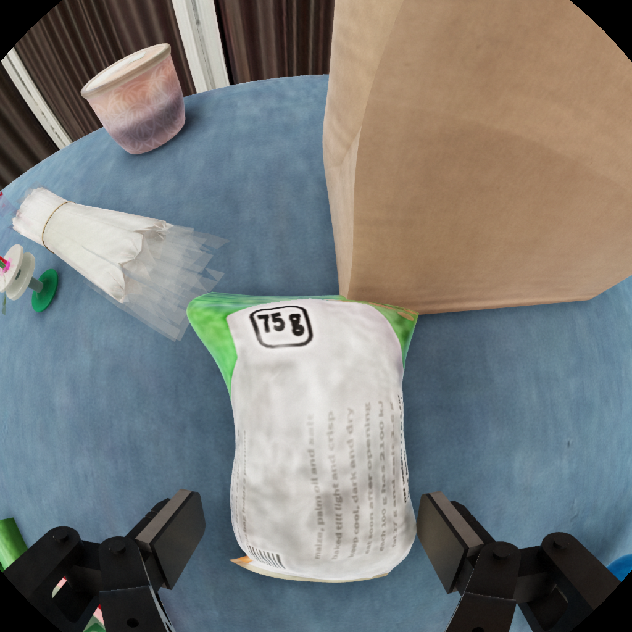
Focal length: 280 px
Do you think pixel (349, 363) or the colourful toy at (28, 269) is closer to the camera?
Pixel (349, 363).
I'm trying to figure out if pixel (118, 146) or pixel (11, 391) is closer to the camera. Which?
Pixel (11, 391).
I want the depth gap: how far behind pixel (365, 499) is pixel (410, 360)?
Roughly 0.062 m.
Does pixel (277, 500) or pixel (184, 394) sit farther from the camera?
Pixel (184, 394).
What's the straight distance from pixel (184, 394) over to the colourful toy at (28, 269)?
Roughly 0.155 m.
